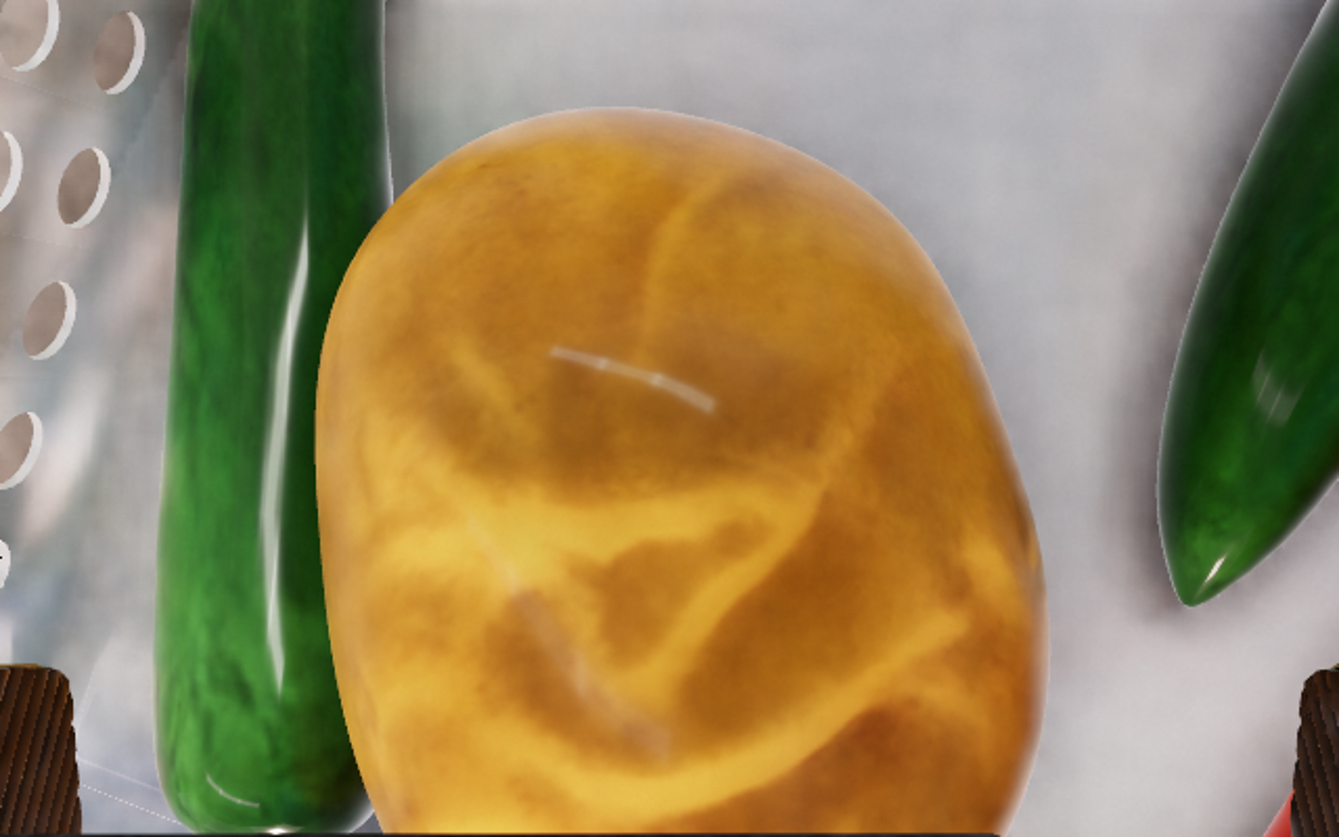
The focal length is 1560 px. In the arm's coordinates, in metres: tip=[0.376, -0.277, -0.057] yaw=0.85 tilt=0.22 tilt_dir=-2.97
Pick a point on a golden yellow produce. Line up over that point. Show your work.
Golden yellow produce: pixel (704, 545)
Spot straight below the gripper: (711, 711)
Error right in the picture ≈ 0.000 m
Error up in the picture ≈ 0.014 m
Picture right, in the arm's axes = (cos(yaw), sin(yaw)) = (cos(0.85), sin(0.85)) = (0.660, 0.751)
Picture up, in the arm's axes = (-sin(yaw), cos(yaw)) = (-0.751, 0.660)
Move = error right * picture right + error up * picture up = 0.000 * (0.660, 0.751) + 0.014 * (-0.751, 0.660) = (-0.011, 0.009) m
New position = tip + move = (0.376, -0.277) + (-0.011, 0.009) = (0.365, -0.268) m
Length of the move = sqrt((-0.011)^2 + 0.009^2) = 0.014 m
Lined up before moving (within 0.02 m)? 0.014 < 0.02, so yes
